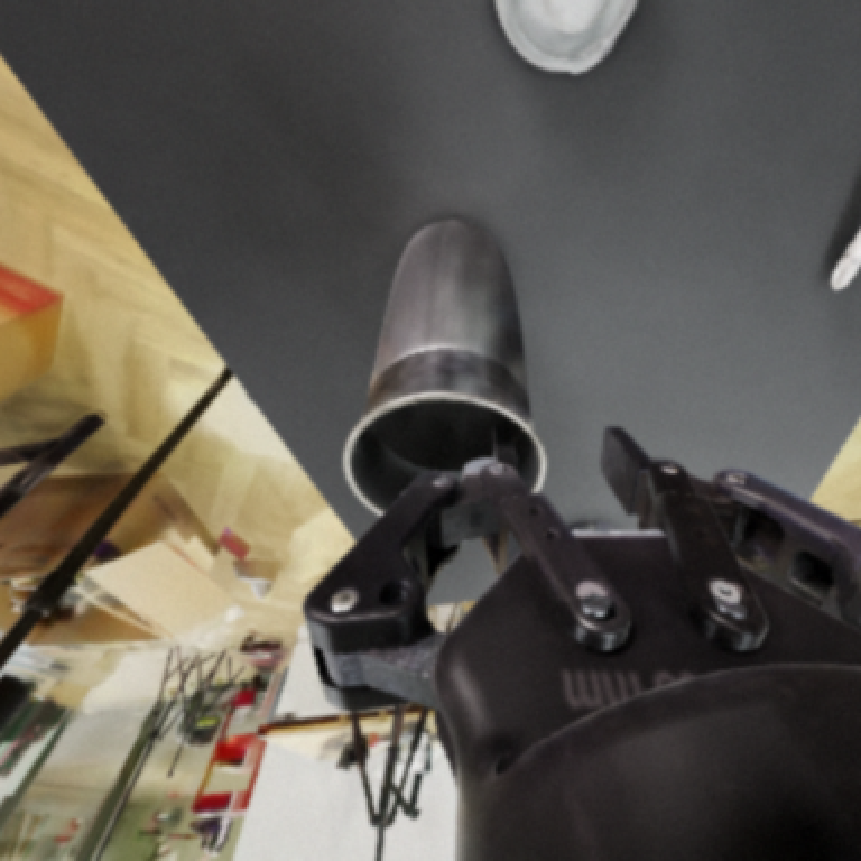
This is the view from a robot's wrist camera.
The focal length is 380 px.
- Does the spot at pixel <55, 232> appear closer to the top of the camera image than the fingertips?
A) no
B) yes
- B)
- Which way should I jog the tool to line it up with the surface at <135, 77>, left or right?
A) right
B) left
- B)
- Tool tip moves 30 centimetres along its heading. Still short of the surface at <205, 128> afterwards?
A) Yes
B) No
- B)
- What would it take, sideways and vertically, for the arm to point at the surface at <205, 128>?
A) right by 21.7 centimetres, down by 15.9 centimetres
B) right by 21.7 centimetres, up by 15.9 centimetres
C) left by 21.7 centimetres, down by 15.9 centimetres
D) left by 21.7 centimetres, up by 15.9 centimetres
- D)
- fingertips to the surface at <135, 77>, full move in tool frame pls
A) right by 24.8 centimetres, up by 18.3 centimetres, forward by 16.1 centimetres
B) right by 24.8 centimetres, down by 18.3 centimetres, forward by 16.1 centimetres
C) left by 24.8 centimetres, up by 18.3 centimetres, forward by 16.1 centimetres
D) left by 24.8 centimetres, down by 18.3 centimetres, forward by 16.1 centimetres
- C)
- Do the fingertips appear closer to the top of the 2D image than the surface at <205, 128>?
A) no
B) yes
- A)
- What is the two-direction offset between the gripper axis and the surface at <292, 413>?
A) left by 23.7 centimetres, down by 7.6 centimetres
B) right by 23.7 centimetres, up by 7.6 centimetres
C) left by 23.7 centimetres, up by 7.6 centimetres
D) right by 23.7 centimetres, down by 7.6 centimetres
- A)
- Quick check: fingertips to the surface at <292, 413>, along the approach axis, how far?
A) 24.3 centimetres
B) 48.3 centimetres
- A)
